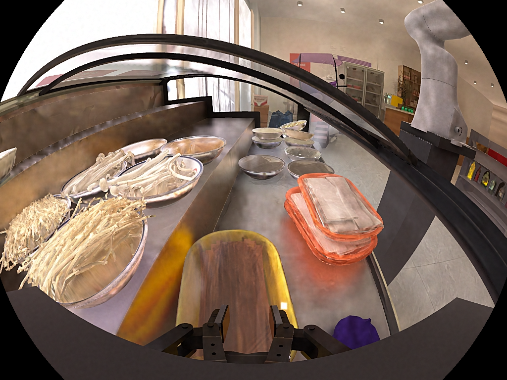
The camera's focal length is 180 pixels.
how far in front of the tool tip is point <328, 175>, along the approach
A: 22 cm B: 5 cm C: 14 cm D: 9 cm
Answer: A
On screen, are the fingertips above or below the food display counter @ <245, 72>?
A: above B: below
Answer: B
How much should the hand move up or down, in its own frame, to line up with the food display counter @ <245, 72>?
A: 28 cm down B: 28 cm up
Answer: B
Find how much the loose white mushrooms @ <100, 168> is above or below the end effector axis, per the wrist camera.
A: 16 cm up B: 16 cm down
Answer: A
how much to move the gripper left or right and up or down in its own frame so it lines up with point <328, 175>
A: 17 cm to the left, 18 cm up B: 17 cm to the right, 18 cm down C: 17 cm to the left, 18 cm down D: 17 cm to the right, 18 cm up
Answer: D
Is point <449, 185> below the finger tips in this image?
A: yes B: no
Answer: B
